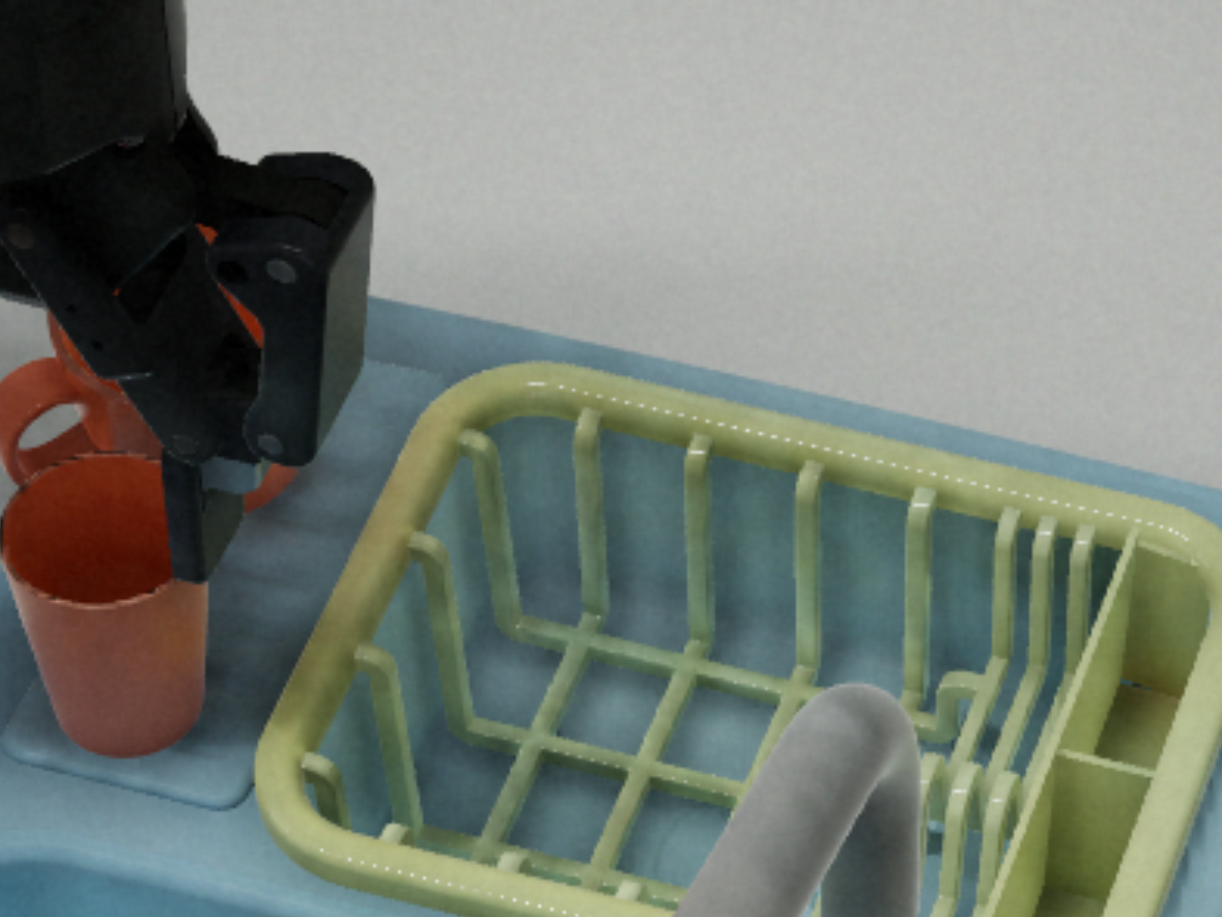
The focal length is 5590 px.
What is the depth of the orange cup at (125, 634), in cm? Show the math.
True size ≈ 6.3 cm
Edge pixels: (63, 460), (166, 748)
Apparent size = sqrt((166 - 63)^2 + (748 - 460)^2) = 306 px
Distance = focal length * true size / apparent size = 5590 * 6.3 / 306 = 115.1 cm
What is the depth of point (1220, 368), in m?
1.33
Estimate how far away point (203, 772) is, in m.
1.12
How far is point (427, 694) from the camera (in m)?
1.20
